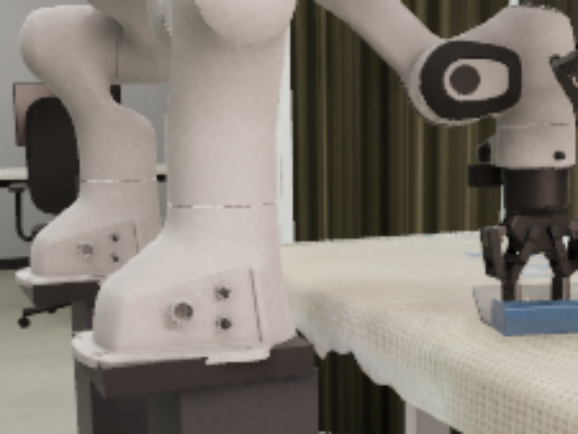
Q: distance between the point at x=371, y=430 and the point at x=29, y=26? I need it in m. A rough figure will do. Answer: About 1.6m.
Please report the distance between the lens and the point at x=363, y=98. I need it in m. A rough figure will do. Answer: About 2.5m.
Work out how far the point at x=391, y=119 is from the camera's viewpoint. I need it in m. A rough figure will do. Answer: About 2.4m.
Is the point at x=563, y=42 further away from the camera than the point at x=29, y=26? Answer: Nope.
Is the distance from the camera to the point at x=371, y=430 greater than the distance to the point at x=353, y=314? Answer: Yep.
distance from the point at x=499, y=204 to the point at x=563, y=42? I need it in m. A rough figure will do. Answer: About 1.4m.
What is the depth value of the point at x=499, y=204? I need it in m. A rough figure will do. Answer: About 2.4m.
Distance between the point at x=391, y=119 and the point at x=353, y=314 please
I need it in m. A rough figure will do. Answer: About 1.3m.
